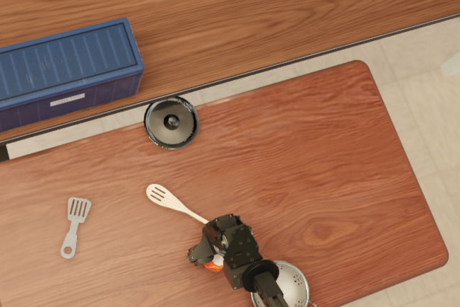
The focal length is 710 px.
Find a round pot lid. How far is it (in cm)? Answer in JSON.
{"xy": [169, 116], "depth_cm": 124.3}
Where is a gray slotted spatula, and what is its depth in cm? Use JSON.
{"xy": [78, 219], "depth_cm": 115.5}
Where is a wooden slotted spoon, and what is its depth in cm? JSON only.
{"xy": [174, 205], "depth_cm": 118.6}
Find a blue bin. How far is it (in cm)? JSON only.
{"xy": [51, 83], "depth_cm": 100.8}
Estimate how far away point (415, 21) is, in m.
1.284
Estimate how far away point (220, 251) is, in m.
1.030
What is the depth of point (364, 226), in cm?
123.3
